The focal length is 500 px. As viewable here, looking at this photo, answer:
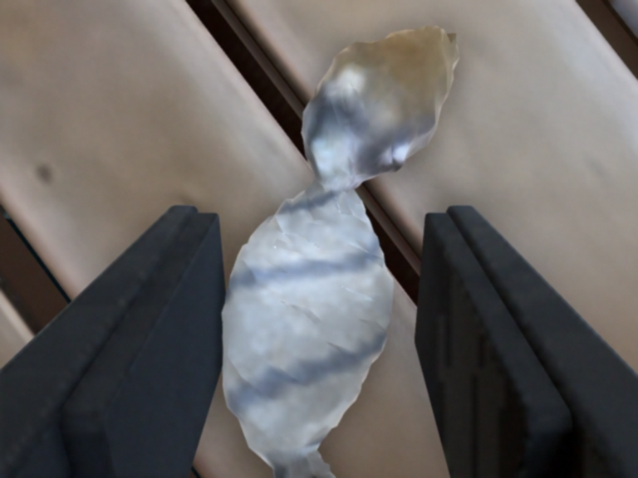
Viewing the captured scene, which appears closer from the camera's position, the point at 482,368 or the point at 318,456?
the point at 482,368

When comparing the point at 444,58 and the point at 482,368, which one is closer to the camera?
the point at 482,368

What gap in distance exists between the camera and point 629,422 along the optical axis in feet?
0.11

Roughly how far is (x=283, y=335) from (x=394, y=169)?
0.03 meters

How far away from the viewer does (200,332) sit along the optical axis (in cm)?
6.2

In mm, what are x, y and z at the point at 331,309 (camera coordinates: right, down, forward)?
(2, 10, 68)

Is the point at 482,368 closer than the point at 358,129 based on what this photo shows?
Yes

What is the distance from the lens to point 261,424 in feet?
0.22

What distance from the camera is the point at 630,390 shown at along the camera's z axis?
0.04 metres

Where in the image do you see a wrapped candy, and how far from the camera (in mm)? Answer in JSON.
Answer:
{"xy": [295, 381], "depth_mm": 67}

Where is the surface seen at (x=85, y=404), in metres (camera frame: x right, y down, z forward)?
(-0.017, 0.012, 0.036)

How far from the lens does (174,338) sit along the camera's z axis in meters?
0.05

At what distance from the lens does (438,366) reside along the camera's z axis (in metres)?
0.06

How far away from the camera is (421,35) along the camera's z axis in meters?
0.07

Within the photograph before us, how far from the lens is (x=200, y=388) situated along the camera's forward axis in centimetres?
6.2

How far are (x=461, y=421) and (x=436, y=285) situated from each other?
18 mm

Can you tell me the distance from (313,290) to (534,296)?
2.9cm
